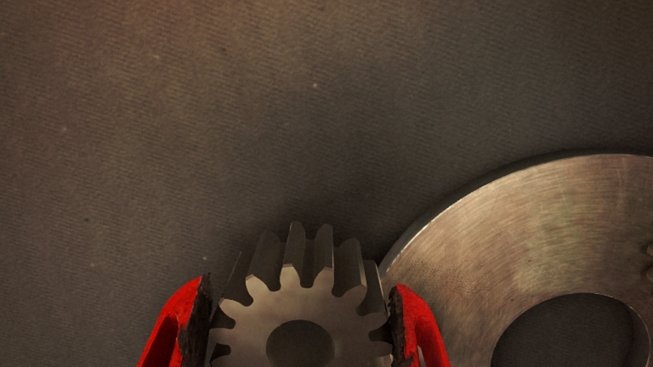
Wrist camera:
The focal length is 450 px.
the point at [577, 307] camera distance (centimeters) = 14.7
the point at [589, 347] depth estimate (centimeters) = 15.2
which nearer the point at [204, 234] or the point at [286, 303] = point at [286, 303]
